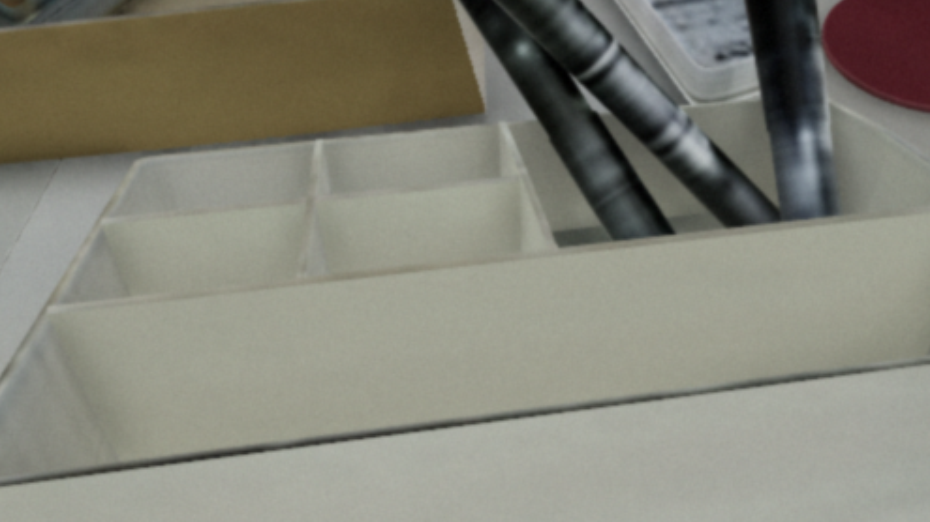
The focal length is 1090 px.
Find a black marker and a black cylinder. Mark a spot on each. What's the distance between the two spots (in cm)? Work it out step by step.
Black marker: pixel (797, 128), depth: about 33.4 cm
Black cylinder: pixel (542, 4), depth: about 32.0 cm
Offset across the image: about 8.7 cm
Depth offset = 33.4 - 32.0 = 1.4 cm
Distance = sqrt(offset across the image^2 + depth offset^2) = sqrt(8.7^2 + 1.4^2) = 8.8 cm
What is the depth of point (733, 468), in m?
0.212
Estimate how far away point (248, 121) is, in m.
0.434
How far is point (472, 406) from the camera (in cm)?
29.0
